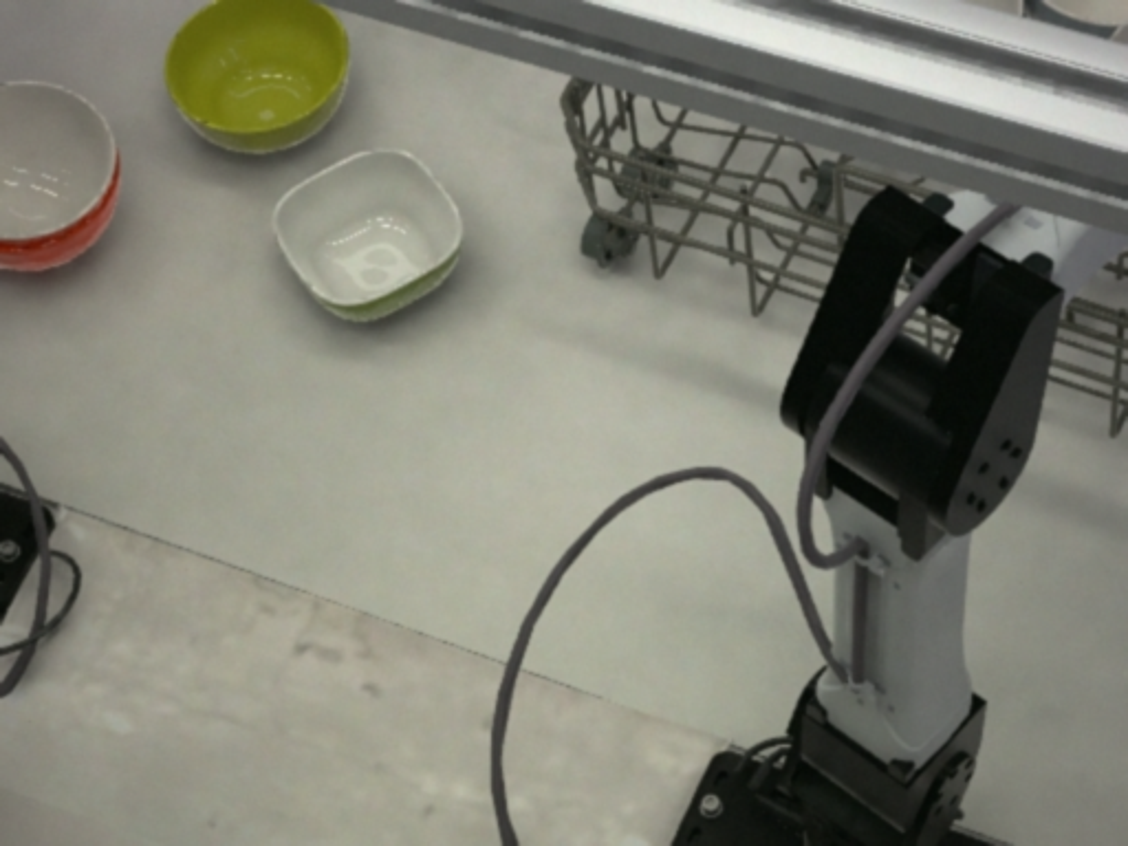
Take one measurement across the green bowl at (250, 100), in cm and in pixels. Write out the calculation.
True span ≈ 11.3 cm
Edge pixels: (165, 76), (347, 76)
Span in pixels = 347 - 165 = 182 px
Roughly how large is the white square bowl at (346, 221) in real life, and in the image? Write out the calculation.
True span ≈ 10.3 cm
Edge pixels: (301, 279), (442, 185)
Span in pixels = √((442 - 301)² + (279 - 185)²) = 169 px
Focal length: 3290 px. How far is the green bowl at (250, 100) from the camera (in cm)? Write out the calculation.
Depth = focal length · true span / span in pixels = 3290 · 11.3 / 182 = 204.3 cm
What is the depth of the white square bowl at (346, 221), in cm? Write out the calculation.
Depth = focal length · true span / span in pixels = 3290 · 10.3 / 169 = 200.5 cm
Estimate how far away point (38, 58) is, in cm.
208.8
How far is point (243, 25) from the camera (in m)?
2.046
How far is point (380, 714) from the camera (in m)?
1.792
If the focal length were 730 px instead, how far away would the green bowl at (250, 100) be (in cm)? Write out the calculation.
Depth = focal length · true span / span in pixels = 730 · 11.3 / 182 = 45.3 cm
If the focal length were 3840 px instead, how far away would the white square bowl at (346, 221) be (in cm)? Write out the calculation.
Depth = focal length · true span / span in pixels = 3840 · 10.3 / 169 = 234.0 cm
